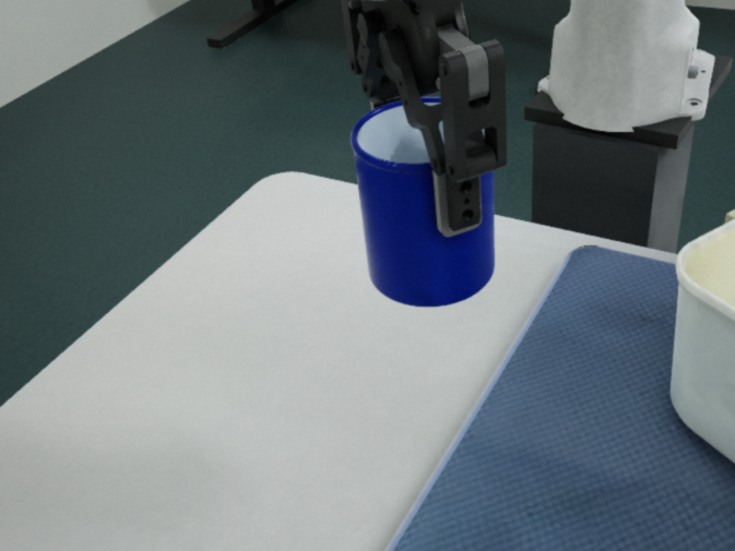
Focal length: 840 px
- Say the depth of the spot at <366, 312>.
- ~28.1 inches.
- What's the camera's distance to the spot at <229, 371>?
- ~26.6 inches.
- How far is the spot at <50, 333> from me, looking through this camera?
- ~76.7 inches.
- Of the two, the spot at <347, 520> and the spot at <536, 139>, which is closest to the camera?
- The spot at <347, 520>.
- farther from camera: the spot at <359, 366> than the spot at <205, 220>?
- No.
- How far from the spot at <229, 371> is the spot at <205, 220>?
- ~64.1 inches.
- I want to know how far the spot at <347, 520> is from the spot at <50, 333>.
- ~61.8 inches.
